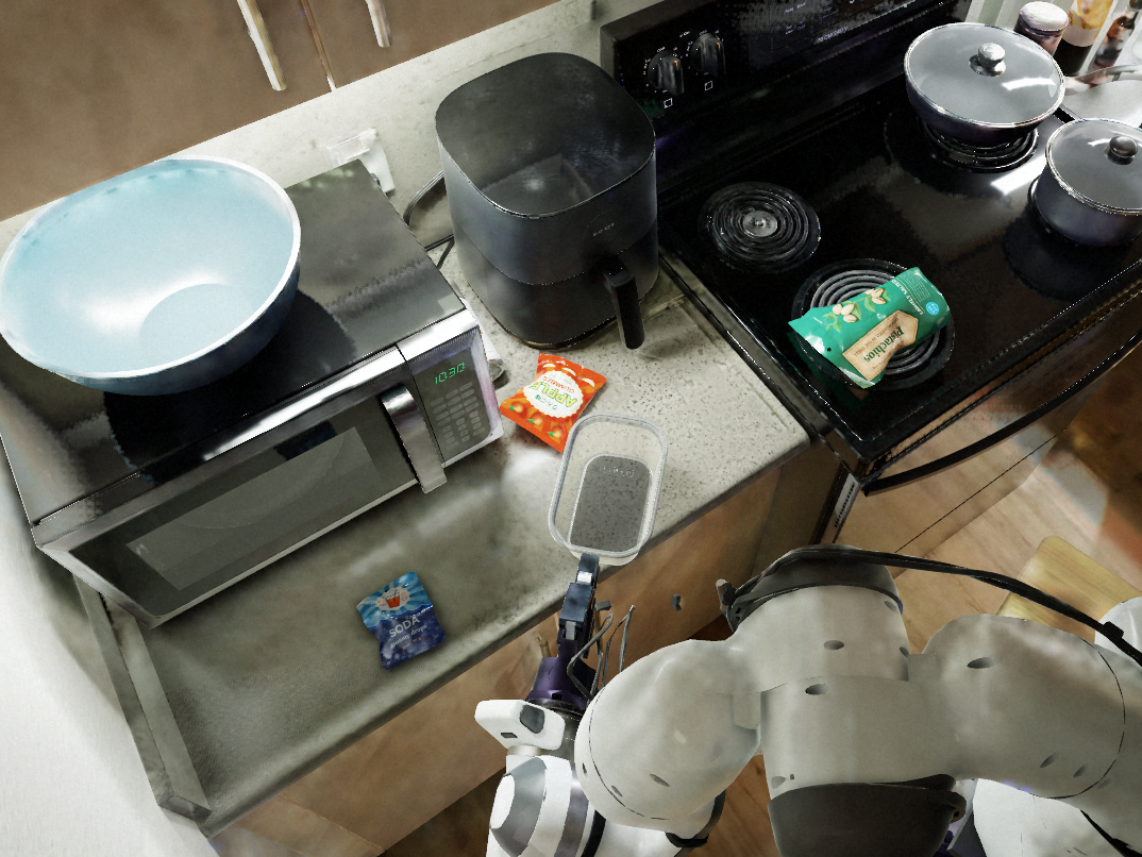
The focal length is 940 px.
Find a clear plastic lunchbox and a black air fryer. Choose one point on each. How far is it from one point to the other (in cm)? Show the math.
Clear plastic lunchbox: pixel (597, 456), depth: about 128.0 cm
Black air fryer: pixel (520, 219), depth: about 115.3 cm
Offset across the image: about 31.8 cm
Depth offset = 128.0 - 115.3 = 12.7 cm
Total distance = sqrt(offset across the image^2 + depth offset^2) = sqrt(31.8^2 + 12.7^2) = 34.2 cm
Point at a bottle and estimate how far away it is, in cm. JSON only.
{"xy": [1092, 7], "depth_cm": 164.0}
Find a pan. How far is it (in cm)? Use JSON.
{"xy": [955, 129], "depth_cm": 152.0}
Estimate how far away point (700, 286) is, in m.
1.396
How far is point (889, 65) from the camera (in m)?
1.649
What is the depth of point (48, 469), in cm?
94.6
